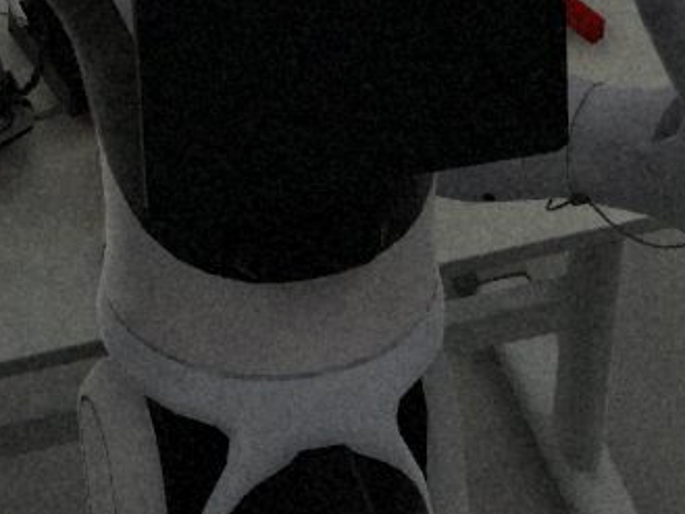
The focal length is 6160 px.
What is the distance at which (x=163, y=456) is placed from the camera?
410.5cm

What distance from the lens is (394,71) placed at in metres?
3.781

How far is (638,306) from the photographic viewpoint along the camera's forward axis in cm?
529.9

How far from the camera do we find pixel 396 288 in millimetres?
4031

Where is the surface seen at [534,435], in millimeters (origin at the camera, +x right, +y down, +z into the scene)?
(162, 151, 5197)

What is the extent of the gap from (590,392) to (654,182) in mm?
950

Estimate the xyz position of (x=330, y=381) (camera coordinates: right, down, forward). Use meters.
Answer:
(-0.008, 0.082, 4.022)

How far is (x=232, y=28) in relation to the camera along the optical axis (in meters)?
3.735

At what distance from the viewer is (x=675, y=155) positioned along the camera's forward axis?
160.73 inches

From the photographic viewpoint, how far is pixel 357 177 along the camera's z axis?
3809mm

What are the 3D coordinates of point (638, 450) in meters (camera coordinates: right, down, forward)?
(0.249, 0.163, 5.190)

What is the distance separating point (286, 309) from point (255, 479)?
0.399 feet

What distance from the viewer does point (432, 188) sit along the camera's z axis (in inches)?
158.85

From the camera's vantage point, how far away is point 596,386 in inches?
198.37
